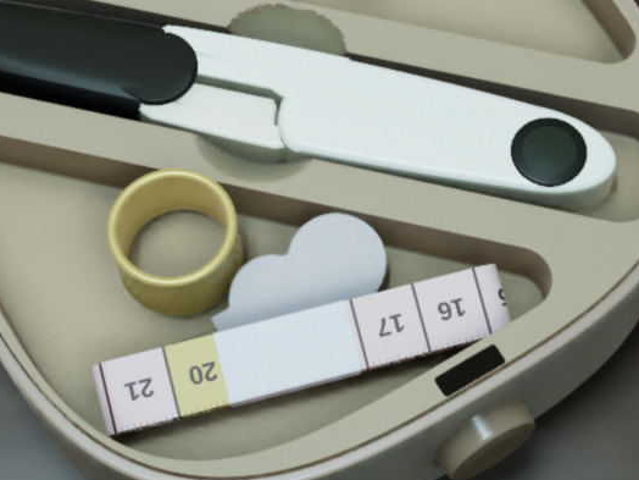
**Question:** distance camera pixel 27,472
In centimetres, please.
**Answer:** 28.9 cm.

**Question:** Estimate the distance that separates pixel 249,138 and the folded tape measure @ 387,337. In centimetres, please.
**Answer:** 4.0 cm.

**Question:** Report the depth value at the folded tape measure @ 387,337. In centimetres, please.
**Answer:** 25.3 cm.

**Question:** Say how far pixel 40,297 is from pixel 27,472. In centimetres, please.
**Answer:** 3.9 cm.

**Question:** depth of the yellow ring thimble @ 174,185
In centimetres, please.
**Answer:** 26.3 cm.

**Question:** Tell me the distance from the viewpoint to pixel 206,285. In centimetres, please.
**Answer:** 25.6 cm.

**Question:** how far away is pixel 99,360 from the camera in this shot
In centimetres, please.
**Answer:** 26.1 cm.

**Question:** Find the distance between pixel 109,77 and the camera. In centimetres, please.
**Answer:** 27.0 cm.

